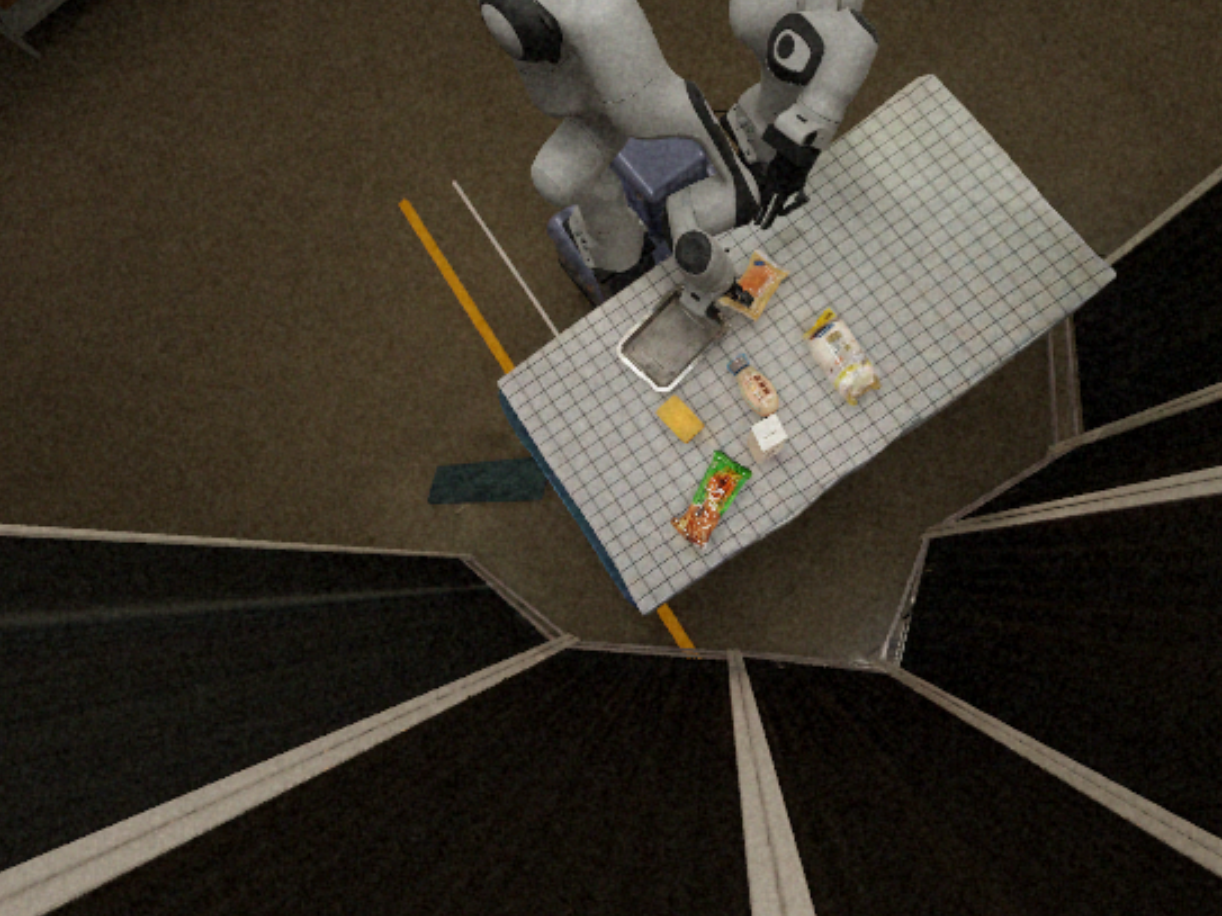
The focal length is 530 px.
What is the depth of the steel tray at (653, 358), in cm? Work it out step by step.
Real size ~ 18.4 cm
Opposite edges: (647, 313), (697, 363)
Size in the image = sqrt((697 - 647)**2 + (363 - 313)**2) = 71 px
Distance = focal length * real size / size in the image = 530 * 18.4 / 71 = 137.4 cm
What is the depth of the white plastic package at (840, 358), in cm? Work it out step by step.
Real size ~ 21.1 cm
Opposite edges: (817, 322), (864, 393)
Size in the image = sqrt((864 - 817)**2 + (393 - 322)**2) = 85 px
Distance = focal length * real size / size in the image = 530 * 21.1 / 85 = 131.6 cm
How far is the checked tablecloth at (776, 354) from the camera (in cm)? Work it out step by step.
Real size ~ 137.6 cm
Opposite edges: (574, 500), (1025, 176)
Size in the image = sqrt((1025 - 574)**2 + (500 - 176)**2) = 555 px
Distance = focal length * real size / size in the image = 530 * 137.6 / 555 = 131.4 cm
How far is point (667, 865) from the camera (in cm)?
52.8
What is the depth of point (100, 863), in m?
0.460
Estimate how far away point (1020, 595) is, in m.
1.181
